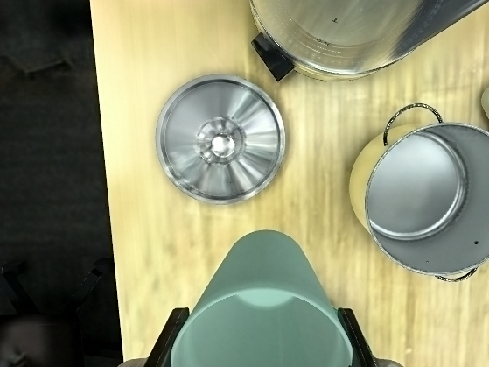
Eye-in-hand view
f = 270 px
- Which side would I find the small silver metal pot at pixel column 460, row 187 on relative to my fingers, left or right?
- right
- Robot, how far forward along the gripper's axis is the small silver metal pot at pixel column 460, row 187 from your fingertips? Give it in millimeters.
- 124 mm
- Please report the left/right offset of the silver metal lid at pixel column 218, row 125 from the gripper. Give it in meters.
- 0.045 m to the left
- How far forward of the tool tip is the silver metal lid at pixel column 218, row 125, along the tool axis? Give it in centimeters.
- 11.7 cm
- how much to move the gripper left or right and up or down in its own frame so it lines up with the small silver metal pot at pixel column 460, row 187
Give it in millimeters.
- 183 mm to the right / 36 mm up
